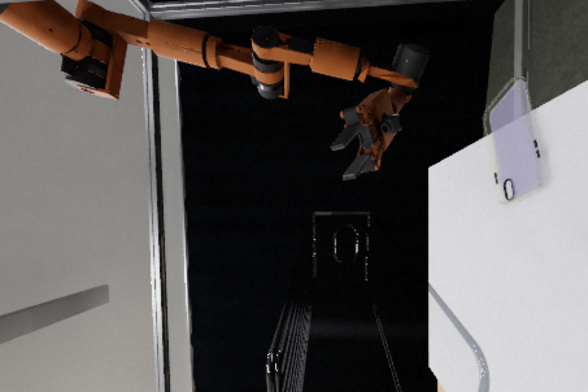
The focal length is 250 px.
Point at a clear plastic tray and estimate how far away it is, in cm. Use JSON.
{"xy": [397, 349], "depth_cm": 8.9}
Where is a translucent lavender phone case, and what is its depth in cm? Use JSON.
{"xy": [515, 122], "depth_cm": 32.1}
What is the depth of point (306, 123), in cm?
154.9
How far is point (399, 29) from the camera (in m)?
1.446
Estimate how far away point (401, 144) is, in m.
1.551
